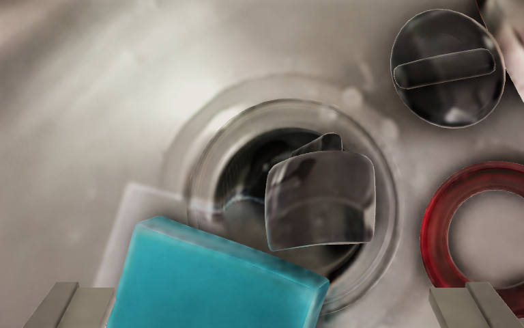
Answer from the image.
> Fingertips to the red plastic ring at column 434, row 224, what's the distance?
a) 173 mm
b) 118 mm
b
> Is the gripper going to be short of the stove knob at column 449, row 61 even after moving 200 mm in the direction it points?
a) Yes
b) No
b
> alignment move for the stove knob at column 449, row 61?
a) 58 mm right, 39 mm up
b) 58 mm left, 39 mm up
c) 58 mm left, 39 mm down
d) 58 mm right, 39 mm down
a
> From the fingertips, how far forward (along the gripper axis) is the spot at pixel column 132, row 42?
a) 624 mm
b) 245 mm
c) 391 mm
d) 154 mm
d
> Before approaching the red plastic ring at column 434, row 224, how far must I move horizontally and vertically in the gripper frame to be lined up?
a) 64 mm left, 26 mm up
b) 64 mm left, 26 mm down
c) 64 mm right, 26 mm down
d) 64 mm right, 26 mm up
c
